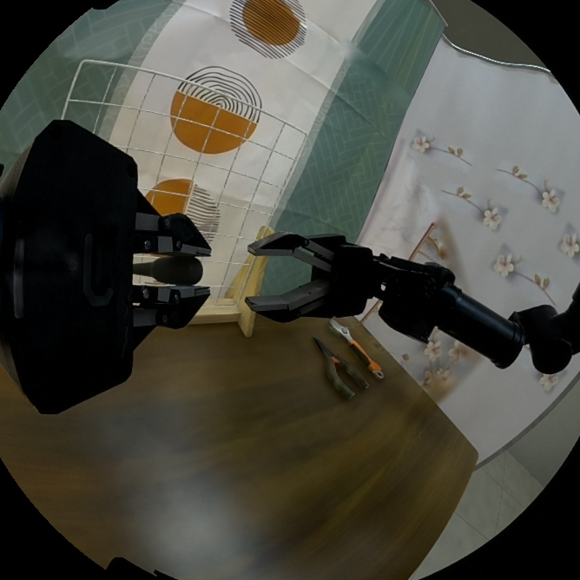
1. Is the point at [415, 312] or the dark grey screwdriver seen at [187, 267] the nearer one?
dark grey screwdriver seen at [187, 267]
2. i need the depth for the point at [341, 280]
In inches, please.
9.5
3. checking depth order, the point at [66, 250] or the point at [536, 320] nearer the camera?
point at [66, 250]
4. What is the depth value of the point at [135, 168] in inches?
2.6
